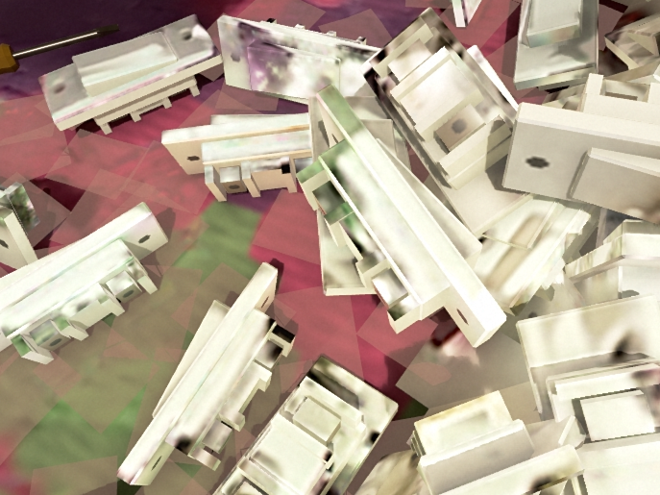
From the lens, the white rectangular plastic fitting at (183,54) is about 8 inches away.
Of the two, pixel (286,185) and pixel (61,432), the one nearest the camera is pixel (61,432).
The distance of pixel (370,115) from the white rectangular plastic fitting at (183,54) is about 3 inches.
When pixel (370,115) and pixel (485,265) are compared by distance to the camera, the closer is pixel (485,265).
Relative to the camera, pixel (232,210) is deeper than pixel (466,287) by 3 inches.
